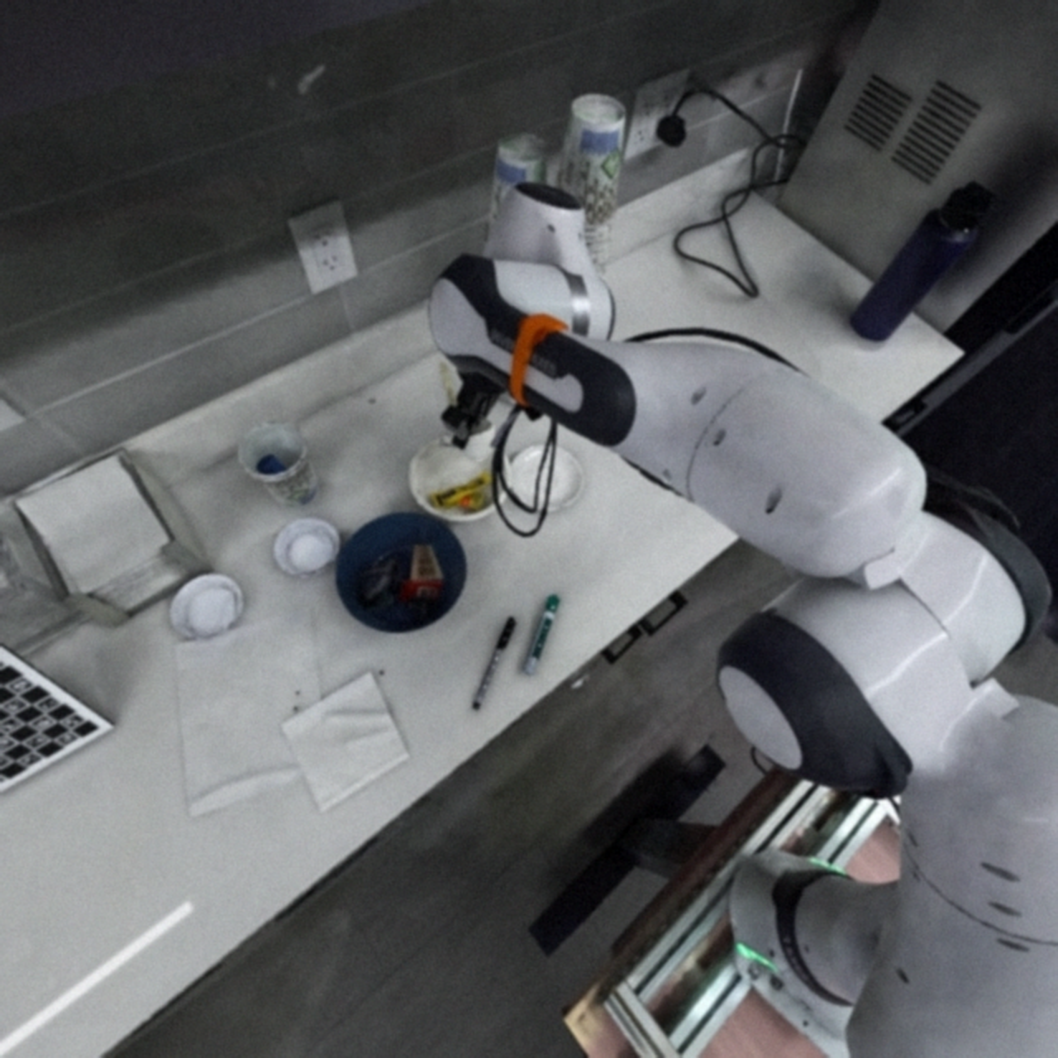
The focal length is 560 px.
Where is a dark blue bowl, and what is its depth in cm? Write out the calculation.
Position in the image: (404, 529)
Edges: (335, 572), (465, 572)
Apparent size = 465 - 335 = 130 px
Actual size ≈ 17.6 cm
Depth = focal length * actual size / apparent size = 560 * 17.6 / 130 = 75.8 cm
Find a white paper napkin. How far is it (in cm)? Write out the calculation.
Position in the image: (265, 686)
Edges: (240, 628), (259, 793)
Apparent size = sqrt((259 - 240)^2 + (793 - 628)^2) = 166 px
Actual size ≈ 21.6 cm
Depth = focal length * actual size / apparent size = 560 * 21.6 / 166 = 72.9 cm
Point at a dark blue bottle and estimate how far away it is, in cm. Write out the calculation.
Position in the image: (906, 268)
Edges: (890, 261), (930, 292)
Apparent size = sqrt((930 - 890)^2 + (292 - 261)^2) = 51 px
Actual size ≈ 9.1 cm
Depth = focal length * actual size / apparent size = 560 * 9.1 / 51 = 99.9 cm
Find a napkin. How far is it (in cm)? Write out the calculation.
Position in the image: (354, 713)
Edges: (321, 701), (368, 781)
Apparent size = sqrt((368 - 321)^2 + (781 - 701)^2) = 93 px
Actual size ≈ 12.1 cm
Depth = focal length * actual size / apparent size = 560 * 12.1 / 93 = 72.9 cm
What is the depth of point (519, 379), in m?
0.43
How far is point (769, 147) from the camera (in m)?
1.22
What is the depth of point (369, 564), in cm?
82.1
